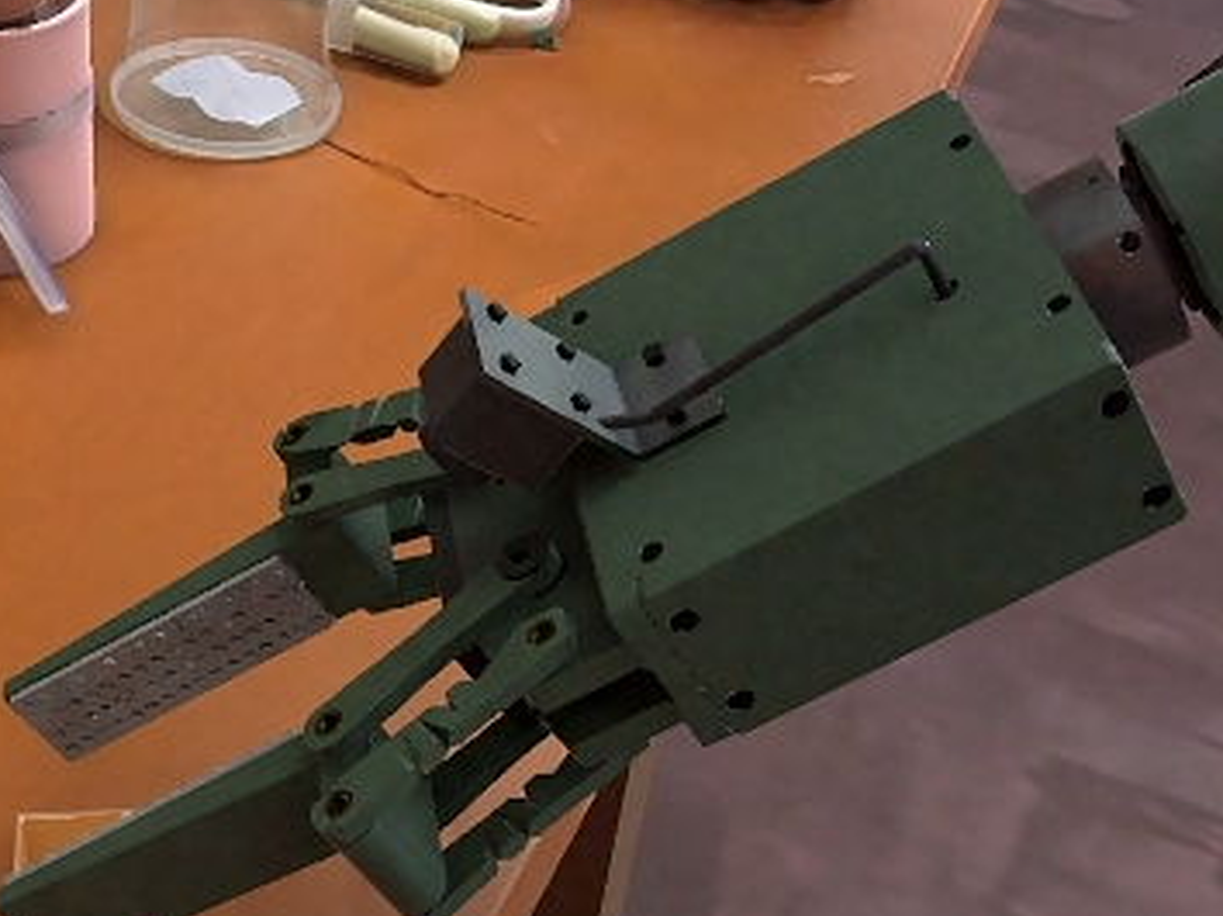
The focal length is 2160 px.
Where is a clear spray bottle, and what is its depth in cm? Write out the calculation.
Pixel: (212, 22)
Endpoints: (128, 9), (327, 16)
Apparent size = √((327 - 128)² + (16 - 9)²) = 199 px
Real size ≈ 6.5 cm
Depth = focal length · real size / apparent size = 2160 · 6.5 / 199 = 70.6 cm
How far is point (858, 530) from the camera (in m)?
0.36
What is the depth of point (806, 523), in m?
0.36
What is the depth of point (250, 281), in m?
0.66
